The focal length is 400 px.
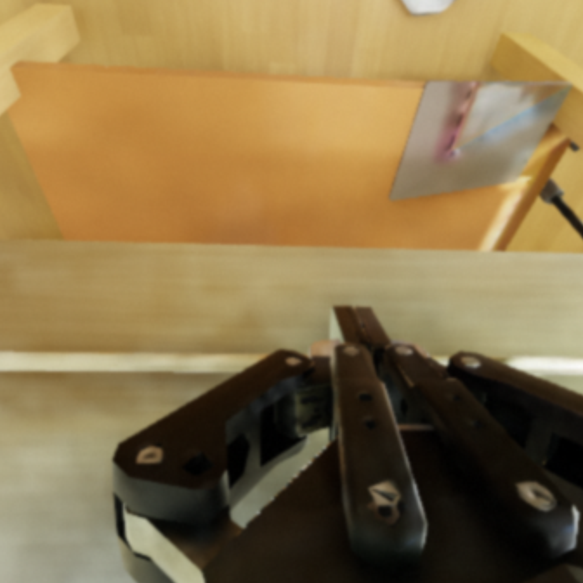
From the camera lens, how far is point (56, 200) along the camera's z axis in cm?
71.4

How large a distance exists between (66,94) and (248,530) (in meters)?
0.68

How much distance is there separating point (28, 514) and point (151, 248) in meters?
0.14

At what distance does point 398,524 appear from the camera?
65 millimetres

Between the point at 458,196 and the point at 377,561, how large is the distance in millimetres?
772

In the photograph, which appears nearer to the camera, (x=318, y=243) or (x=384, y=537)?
(x=384, y=537)

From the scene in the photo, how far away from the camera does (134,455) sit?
0.266 feet

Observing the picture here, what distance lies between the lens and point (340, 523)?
0.07 m

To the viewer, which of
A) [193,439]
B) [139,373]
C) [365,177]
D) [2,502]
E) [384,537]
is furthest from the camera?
[365,177]

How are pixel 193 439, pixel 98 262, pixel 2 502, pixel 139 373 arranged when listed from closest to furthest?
pixel 193 439 → pixel 2 502 → pixel 139 373 → pixel 98 262

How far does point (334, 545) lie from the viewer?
69 millimetres

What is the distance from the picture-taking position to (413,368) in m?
0.12

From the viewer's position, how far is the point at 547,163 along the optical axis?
0.69m

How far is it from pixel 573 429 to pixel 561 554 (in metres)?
0.04

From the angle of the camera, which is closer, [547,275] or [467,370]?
[467,370]

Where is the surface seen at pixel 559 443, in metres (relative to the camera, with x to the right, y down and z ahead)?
(0.073, 0.040, 0.113)

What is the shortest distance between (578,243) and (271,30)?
108.1 cm

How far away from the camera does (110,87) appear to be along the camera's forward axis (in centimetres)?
56.3

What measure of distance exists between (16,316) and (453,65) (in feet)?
2.96

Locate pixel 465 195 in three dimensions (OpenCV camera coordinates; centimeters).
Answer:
(32.6, -18.5, 73.5)

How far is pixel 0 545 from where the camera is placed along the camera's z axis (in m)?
0.15

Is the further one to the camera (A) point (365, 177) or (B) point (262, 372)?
(A) point (365, 177)

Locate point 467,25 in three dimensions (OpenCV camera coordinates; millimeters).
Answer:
(346, -526, 739)
